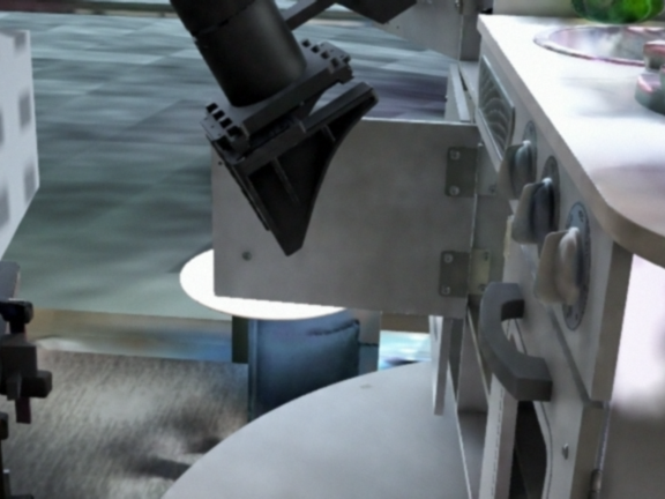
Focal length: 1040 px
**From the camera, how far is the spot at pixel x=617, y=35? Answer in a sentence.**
I'd say 32.3 inches.

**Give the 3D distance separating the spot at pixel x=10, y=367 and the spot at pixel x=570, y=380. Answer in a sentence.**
The distance is about 28.1 inches.

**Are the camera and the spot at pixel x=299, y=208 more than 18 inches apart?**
yes

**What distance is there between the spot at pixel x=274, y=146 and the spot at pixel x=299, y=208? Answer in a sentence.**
They're about 2.3 inches apart.

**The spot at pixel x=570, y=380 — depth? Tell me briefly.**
Depth: 18.6 inches.

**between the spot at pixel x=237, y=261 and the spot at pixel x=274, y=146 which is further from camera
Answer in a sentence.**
The spot at pixel x=237, y=261 is deeper.

